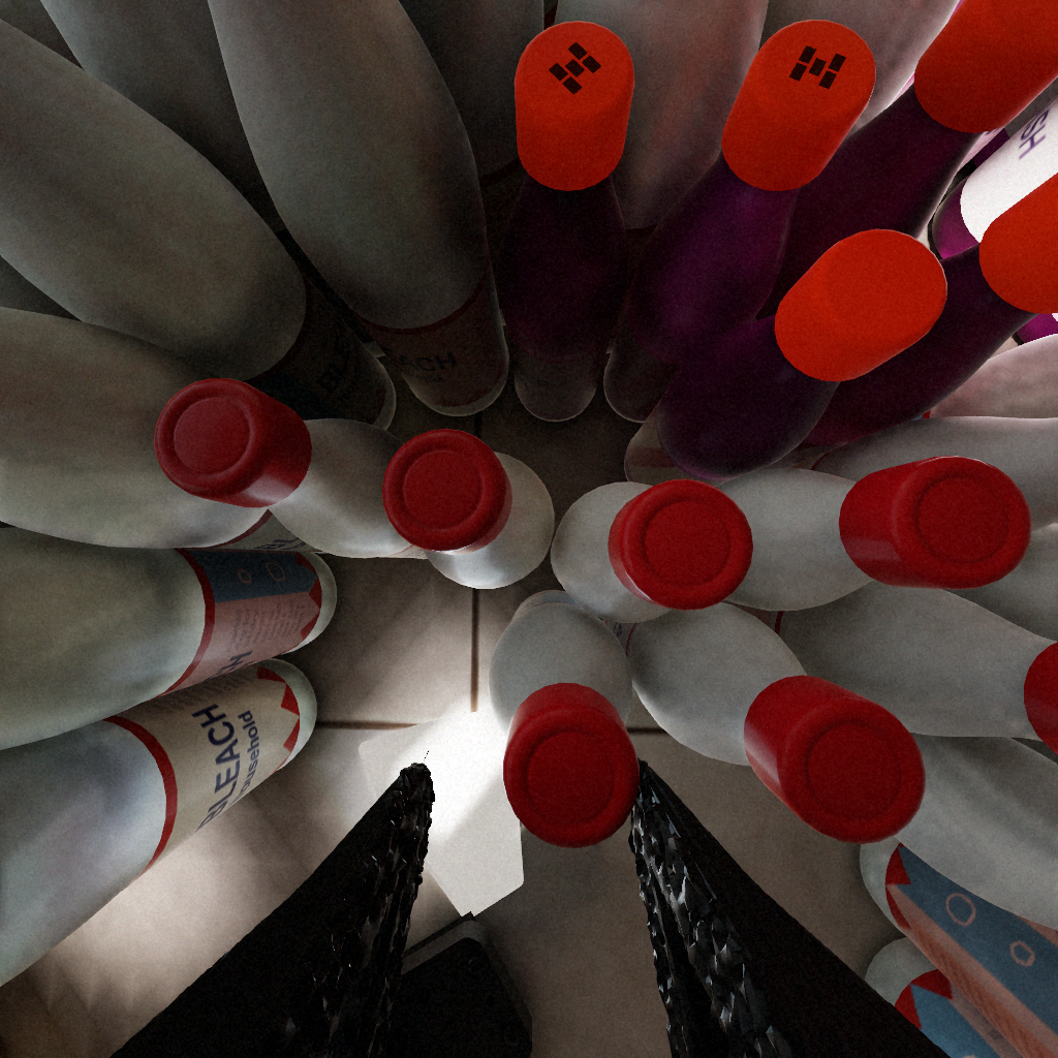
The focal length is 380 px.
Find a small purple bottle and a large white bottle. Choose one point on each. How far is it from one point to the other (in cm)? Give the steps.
Small purple bottle: at (552, 267), depth ~ 13.0 cm
Large white bottle: at (359, 118), depth ~ 9.4 cm
Offset across the image ~ 5.1 cm
Depth offset = 13.0 - 9.4 = 3.6 cm
Distance = sqrt(offset across the image**2 + depth offset**2) = sqrt(5.1**2 + 3.6**2) = 6.2 cm
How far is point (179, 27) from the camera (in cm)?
10.7
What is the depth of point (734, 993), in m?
0.046
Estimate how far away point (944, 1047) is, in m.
0.178
